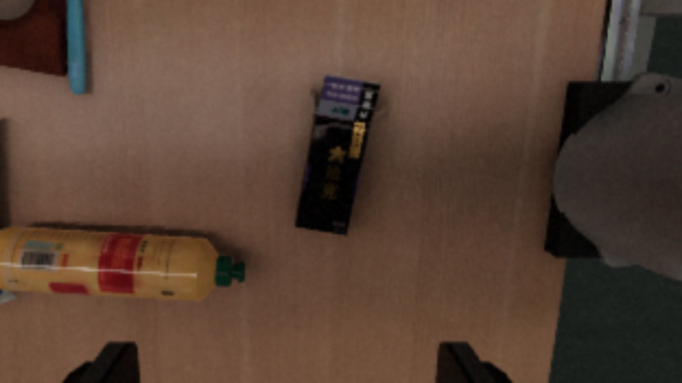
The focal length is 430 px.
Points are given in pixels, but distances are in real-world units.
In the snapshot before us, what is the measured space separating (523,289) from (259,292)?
0.282 meters

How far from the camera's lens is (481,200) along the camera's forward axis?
1.491 ft

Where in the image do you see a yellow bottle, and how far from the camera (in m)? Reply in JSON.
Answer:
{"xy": [29, 261], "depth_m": 0.353}

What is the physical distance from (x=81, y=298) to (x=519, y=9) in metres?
0.518

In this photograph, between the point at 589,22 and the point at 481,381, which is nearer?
the point at 481,381

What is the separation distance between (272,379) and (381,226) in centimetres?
21.2

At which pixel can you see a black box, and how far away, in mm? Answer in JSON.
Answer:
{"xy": [322, 178], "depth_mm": 395}

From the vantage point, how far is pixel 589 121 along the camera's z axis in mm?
425

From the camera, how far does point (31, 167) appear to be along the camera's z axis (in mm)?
389

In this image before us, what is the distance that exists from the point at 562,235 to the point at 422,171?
149 mm

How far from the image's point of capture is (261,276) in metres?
0.445

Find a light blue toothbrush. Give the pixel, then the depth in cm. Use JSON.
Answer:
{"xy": [75, 40], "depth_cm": 36.0}

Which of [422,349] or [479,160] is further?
[422,349]

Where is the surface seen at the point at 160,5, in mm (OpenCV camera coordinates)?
(-165, -169, 373)

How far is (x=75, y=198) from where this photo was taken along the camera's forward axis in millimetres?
402

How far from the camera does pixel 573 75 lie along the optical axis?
0.436m

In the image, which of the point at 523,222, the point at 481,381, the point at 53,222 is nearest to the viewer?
the point at 481,381

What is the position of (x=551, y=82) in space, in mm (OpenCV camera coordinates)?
(198, -105, 435)

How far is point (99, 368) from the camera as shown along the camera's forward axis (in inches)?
3.95

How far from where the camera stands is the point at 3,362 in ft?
1.415
